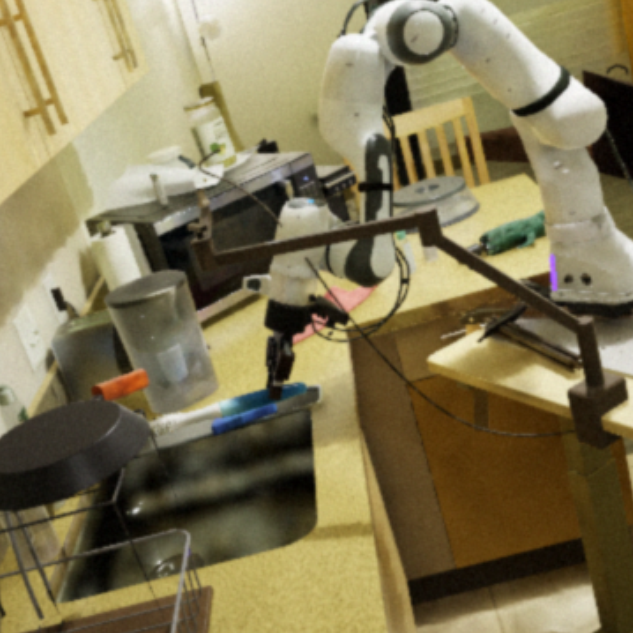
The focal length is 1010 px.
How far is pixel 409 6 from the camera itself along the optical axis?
5.483ft

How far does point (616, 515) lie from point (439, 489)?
1.478 ft

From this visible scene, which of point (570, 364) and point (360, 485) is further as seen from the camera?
point (570, 364)

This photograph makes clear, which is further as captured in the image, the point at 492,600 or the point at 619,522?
the point at 492,600

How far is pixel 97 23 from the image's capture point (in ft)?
7.23

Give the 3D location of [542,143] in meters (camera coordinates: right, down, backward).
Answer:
(0.418, -0.319, -1.893)

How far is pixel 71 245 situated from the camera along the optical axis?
105.68 inches

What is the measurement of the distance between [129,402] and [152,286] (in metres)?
0.32

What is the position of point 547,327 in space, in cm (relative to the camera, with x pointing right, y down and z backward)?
(44.0, 2.0, -193.1)

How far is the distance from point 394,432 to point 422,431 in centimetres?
6.7

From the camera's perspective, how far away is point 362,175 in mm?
1738

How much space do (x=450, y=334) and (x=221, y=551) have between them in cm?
75.9

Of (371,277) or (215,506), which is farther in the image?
(215,506)

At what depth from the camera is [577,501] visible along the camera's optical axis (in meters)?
2.16

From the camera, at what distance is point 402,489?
245.4 centimetres

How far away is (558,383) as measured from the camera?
1.73 meters

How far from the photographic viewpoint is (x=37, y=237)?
2.43 metres
